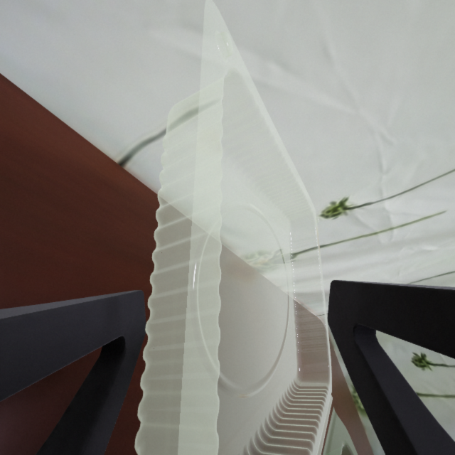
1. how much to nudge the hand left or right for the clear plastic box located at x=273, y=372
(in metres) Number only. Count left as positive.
-0.027
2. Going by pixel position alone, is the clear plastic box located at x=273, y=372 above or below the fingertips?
below
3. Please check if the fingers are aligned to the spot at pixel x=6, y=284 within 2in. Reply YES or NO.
NO
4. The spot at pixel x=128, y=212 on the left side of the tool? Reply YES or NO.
YES
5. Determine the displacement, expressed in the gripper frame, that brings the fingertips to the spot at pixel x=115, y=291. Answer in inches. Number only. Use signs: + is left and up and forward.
(2.6, -0.9, 2.3)
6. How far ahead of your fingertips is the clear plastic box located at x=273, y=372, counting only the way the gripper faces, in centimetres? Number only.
6.4
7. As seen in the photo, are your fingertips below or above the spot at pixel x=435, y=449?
above
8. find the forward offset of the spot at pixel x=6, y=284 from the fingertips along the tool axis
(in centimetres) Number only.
1.9
